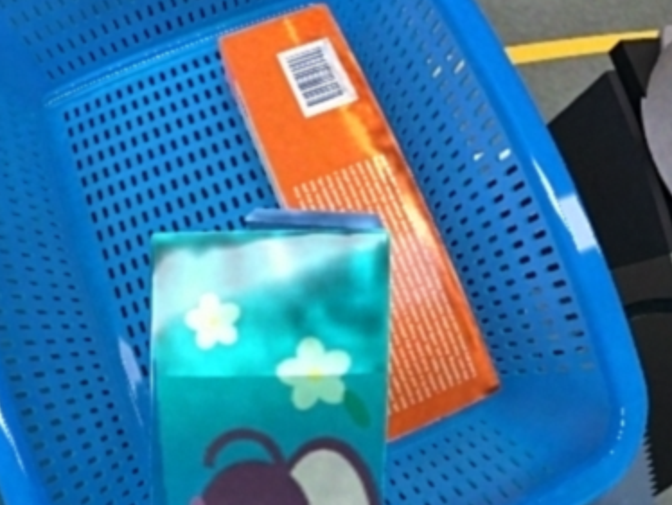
Ranking the blue basket at (x=538, y=408) and the spot at pixel (x=633, y=363) by depth, the farther comes out as the blue basket at (x=538, y=408).
Taking depth into account, the blue basket at (x=538, y=408) and the spot at pixel (x=545, y=239) are 90 millimetres apart.
The camera sees the spot at pixel (x=414, y=200) at a depth of 261 millimetres.
The spot at pixel (x=295, y=462) has a depth from the camera of 112 millimetres.
Comparing the spot at pixel (x=17, y=473) with the spot at pixel (x=90, y=186), the object at greater depth is the spot at pixel (x=90, y=186).
